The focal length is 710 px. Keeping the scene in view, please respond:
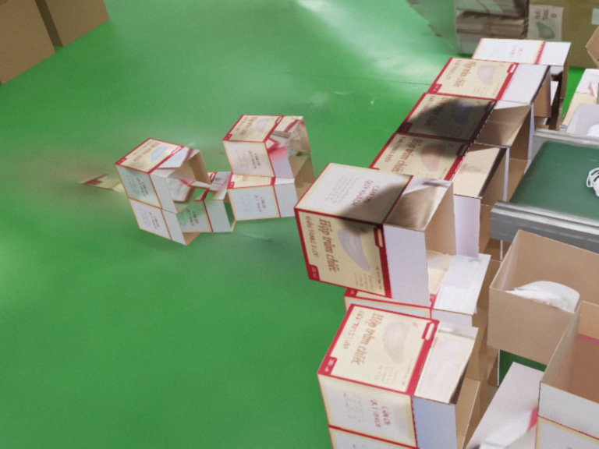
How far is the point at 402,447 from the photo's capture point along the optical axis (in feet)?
4.852

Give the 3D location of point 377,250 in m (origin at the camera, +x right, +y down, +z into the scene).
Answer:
(0.160, 0.053, 1.449)

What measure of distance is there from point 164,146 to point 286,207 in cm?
57.0

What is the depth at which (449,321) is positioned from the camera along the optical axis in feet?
4.946

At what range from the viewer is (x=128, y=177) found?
2916 millimetres

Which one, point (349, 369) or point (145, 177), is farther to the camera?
point (145, 177)

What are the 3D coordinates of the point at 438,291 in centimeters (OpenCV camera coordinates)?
(30.3, 14.5, 154.3)

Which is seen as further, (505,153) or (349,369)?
(505,153)

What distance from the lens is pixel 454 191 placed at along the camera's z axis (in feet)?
5.065

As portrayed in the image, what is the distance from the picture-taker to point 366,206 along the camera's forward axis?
4.758 feet

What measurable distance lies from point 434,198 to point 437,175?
17.9 cm

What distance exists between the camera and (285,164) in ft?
9.501

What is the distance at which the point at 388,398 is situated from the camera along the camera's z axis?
1.391m

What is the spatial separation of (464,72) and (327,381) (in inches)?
39.07

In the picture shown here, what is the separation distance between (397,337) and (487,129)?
582 mm

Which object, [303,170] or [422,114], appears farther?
[303,170]

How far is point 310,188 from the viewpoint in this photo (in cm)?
153.2
